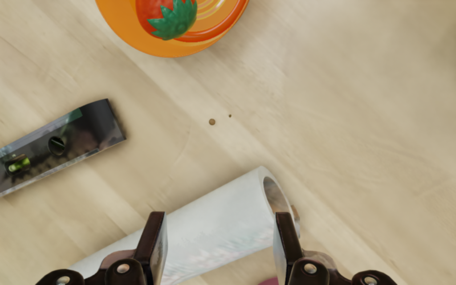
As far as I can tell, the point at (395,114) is 271mm from the camera.
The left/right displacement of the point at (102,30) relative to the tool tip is 104mm left.
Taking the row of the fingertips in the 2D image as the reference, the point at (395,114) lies above it.
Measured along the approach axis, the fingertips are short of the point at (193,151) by 147mm.
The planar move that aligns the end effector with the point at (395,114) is 124mm right and 23mm up.
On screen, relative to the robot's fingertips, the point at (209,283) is lower.
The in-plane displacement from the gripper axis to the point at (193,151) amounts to 26mm left and 21mm down.
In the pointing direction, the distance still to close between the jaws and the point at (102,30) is 182mm.
